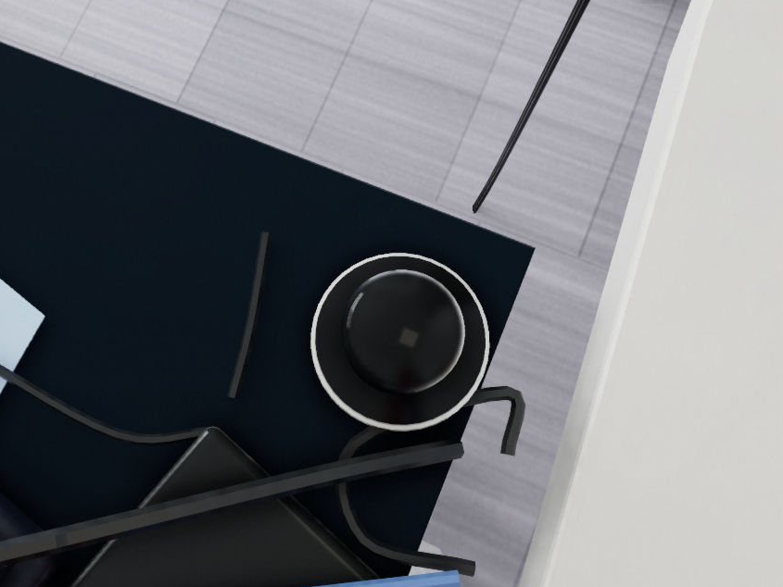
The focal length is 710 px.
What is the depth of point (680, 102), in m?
0.208
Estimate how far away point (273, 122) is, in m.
1.010
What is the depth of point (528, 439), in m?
0.886
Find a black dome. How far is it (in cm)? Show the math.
Position in the image: (389, 310)
Edge pixels: (319, 302), (479, 382)
Size in pixels = √((479 − 319)² + (382 − 302)²) = 179 px
Real size ≈ 5.0 cm
Distance = focal length × real size / size in pixels = 710 × 5.0 / 179 = 19.8 cm
